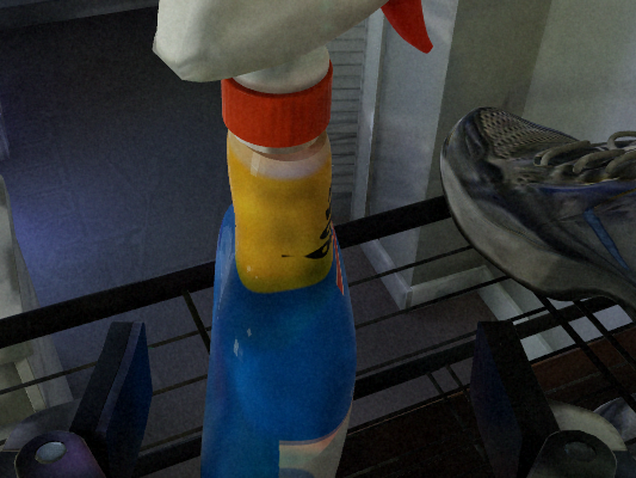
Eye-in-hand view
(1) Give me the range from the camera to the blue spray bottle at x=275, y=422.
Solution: 0.262 metres
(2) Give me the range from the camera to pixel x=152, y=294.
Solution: 0.432 metres
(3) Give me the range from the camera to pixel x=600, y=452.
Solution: 0.127 metres
